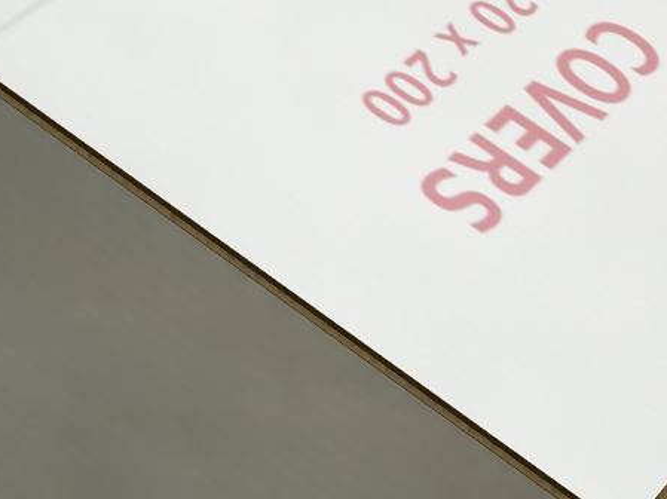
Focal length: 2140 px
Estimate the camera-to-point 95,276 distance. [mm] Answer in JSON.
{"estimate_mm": 719}

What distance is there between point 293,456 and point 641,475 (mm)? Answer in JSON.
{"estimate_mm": 118}

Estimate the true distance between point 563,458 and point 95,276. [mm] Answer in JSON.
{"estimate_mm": 170}

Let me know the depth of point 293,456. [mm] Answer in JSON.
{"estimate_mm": 711}

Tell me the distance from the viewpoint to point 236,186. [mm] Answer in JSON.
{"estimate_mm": 699}

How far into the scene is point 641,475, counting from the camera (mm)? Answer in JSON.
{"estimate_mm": 667}

